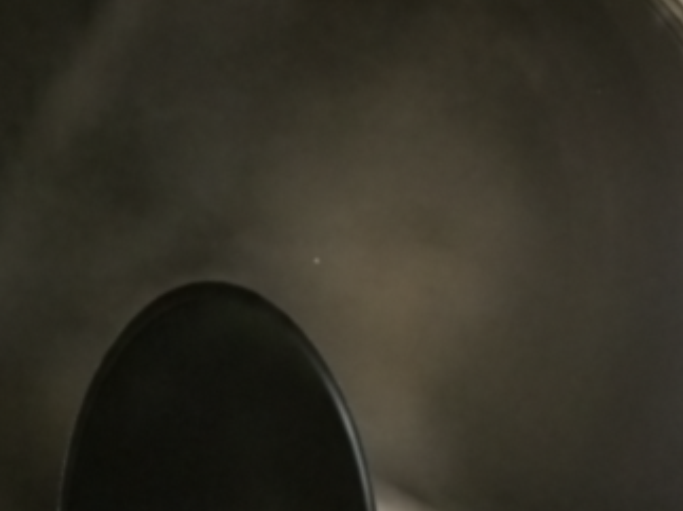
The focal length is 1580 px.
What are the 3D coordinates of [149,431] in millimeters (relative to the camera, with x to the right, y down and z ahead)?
(-20, 19, 166)

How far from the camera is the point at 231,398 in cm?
16.5

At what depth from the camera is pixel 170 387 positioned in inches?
6.50

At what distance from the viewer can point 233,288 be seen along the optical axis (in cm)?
16.5

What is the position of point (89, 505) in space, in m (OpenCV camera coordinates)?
(-0.027, 0.027, 0.168)

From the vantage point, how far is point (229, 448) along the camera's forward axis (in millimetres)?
166

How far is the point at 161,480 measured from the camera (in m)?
0.167

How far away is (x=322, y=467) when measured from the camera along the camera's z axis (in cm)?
16.8

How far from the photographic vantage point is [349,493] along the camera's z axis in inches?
6.68

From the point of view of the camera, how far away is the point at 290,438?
16.7 centimetres

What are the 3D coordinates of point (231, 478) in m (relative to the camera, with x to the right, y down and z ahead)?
(-0.012, 0.024, 0.167)

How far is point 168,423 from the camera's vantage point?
0.166 metres

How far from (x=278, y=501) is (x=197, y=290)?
0.080 feet
